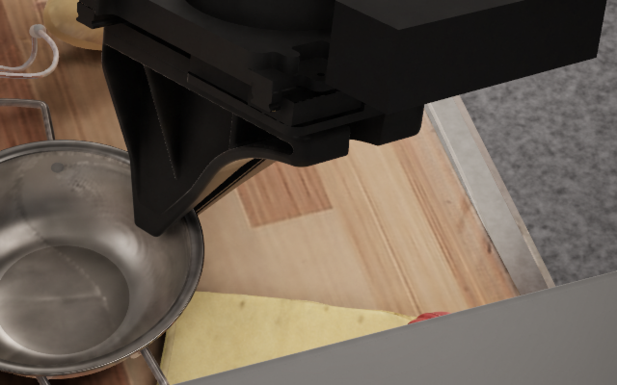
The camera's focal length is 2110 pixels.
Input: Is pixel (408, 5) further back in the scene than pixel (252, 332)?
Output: no
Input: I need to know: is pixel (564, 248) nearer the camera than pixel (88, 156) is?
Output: no
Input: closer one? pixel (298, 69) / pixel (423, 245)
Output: pixel (298, 69)
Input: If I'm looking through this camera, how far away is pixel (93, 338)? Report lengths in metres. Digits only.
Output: 0.727
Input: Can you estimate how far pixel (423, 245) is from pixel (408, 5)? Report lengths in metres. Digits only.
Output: 0.185
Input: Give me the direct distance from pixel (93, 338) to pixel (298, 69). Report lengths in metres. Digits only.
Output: 0.146
